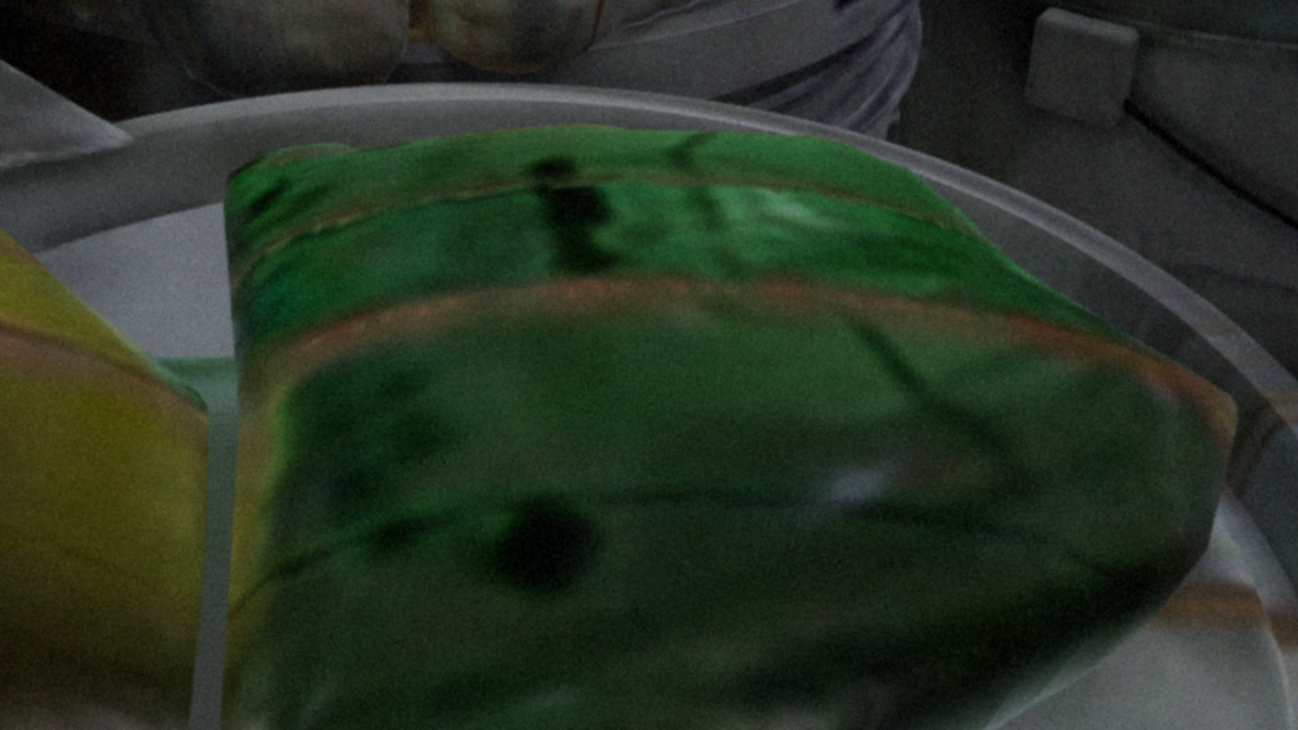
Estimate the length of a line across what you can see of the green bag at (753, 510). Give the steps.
Physical span: about 12.1 cm
Endpoints: (234, 504), (1215, 516)
Apparent span = sqrt((1215 - 234)^2 + (516 - 504)^2) = 981 px
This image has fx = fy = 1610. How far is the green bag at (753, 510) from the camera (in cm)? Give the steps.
Depth = focal length * physical span / apparent span = 1610 * 12.1 / 981 = 19.9 cm
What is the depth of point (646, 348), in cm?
19.6
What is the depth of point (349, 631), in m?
0.174
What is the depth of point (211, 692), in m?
0.228
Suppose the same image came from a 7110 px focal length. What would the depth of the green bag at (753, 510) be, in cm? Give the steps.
Depth = focal length * physical span / apparent span = 7110 * 12.1 / 981 = 87.7 cm
